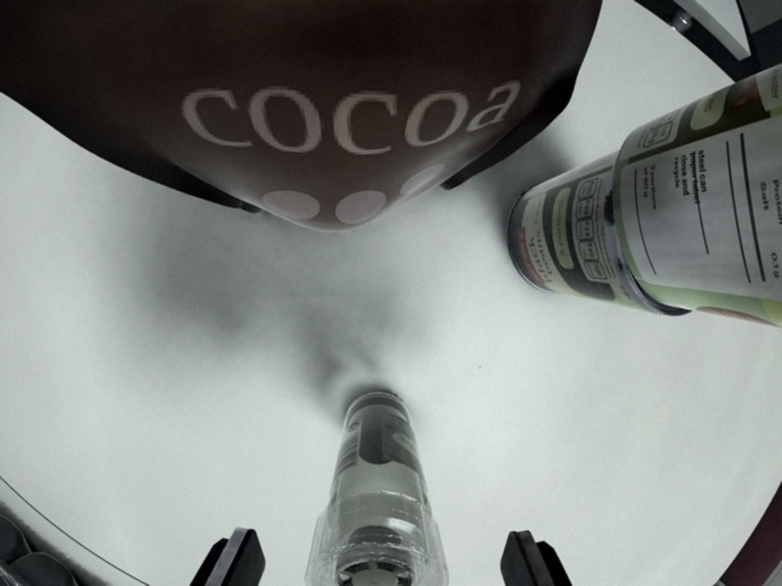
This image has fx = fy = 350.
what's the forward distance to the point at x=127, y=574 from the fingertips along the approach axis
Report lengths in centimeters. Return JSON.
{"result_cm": 9.1}
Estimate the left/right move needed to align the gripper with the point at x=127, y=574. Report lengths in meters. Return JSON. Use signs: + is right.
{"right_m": -0.315}
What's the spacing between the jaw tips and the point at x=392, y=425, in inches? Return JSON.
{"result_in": 2.5}
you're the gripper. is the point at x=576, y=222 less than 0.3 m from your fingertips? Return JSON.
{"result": true}
